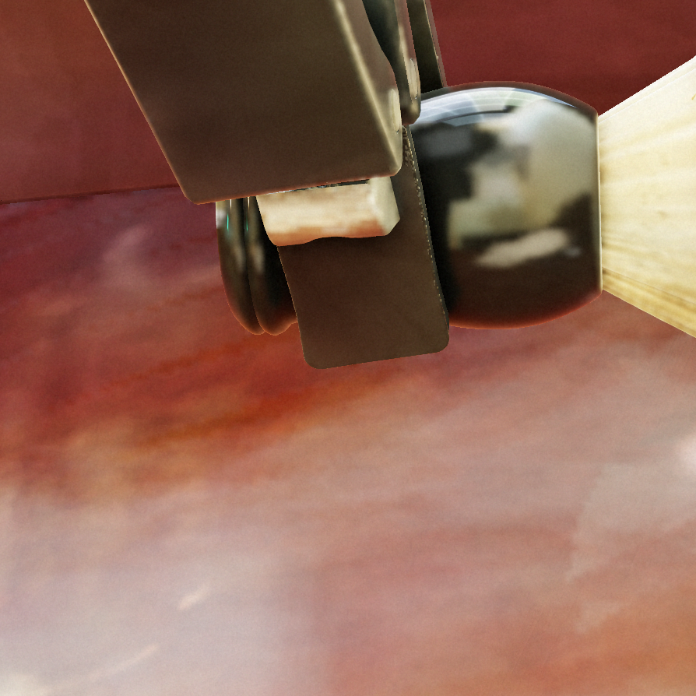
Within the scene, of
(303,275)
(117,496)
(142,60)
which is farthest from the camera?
(117,496)

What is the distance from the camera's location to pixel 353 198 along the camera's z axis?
0.904ft

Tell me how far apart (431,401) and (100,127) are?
99 millimetres

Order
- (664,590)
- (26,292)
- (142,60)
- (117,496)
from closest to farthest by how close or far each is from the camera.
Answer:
(142,60)
(664,590)
(117,496)
(26,292)

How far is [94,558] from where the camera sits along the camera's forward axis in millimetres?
343

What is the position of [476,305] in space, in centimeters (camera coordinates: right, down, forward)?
(1.8, -0.6, 30.6)

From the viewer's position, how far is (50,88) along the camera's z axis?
1.368 feet

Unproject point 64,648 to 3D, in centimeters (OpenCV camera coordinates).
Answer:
(-4.3, 4.5, 32.6)

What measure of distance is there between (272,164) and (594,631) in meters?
0.10

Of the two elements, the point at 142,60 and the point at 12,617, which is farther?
the point at 12,617

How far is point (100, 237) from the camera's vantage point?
420 mm

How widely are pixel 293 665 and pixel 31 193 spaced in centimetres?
14.8

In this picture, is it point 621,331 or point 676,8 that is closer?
point 621,331

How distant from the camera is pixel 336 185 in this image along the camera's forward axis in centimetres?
27.5

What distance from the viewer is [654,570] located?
0.33 m

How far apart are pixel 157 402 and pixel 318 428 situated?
0.03m

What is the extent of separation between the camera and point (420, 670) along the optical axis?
1.032 feet

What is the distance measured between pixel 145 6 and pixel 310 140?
0.03 m

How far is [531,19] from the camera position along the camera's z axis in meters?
0.41

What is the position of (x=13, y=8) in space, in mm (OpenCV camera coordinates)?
(-63, -64, 407)

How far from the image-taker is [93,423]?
371mm

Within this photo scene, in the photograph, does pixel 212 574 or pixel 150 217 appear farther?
pixel 150 217

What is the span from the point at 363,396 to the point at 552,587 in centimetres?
5.9
